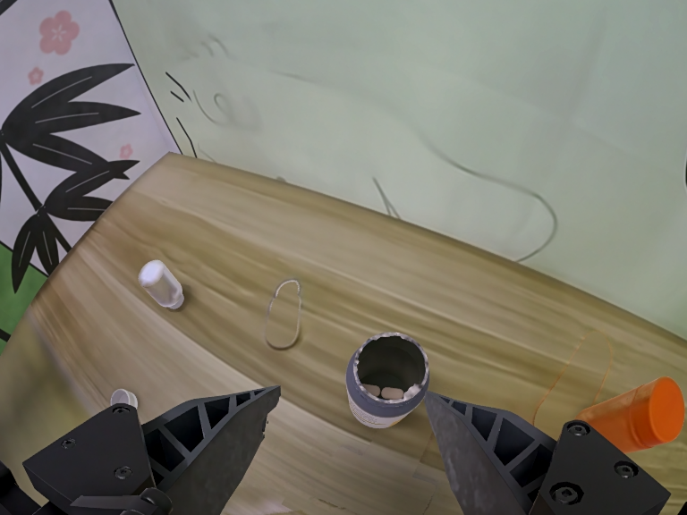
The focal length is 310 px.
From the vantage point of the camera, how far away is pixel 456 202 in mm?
301

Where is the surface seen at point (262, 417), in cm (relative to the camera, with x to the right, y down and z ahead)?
(-2.7, 5.3, 9.0)

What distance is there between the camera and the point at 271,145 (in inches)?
14.42

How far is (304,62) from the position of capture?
24.9cm

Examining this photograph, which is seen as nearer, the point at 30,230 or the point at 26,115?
the point at 26,115

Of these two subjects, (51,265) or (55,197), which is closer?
(55,197)

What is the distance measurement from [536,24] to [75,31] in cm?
53.0

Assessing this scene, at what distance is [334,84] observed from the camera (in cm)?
25.8

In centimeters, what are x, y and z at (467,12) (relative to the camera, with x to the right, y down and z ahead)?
(8.5, -16.9, 15.3)

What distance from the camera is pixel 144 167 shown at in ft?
1.53

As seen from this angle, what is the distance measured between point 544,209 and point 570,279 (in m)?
0.11

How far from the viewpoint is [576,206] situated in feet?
0.73

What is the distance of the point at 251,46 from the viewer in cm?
25.2

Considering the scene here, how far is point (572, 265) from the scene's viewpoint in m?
0.28

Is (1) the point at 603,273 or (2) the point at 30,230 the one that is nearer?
(1) the point at 603,273

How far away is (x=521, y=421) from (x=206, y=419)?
0.08 m

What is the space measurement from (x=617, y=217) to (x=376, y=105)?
250 millimetres
